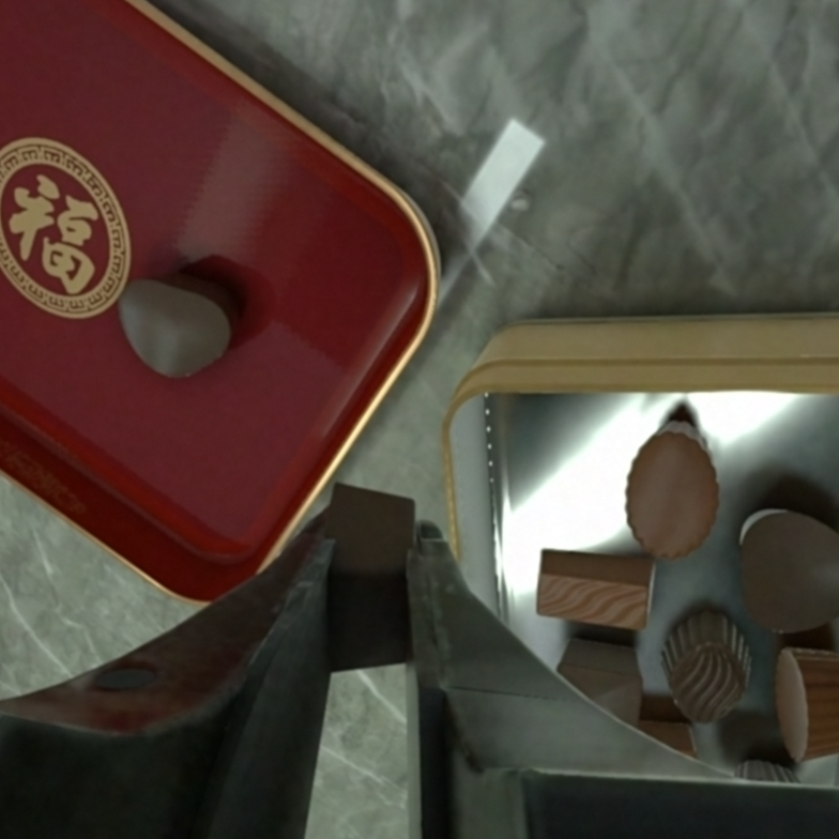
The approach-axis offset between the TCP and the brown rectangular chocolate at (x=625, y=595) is 2 centimeters.
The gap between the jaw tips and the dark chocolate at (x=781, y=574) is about 12 centimeters.
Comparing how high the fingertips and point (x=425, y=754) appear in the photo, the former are higher.
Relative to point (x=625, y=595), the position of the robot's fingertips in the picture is higher.
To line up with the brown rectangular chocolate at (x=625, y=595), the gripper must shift right.
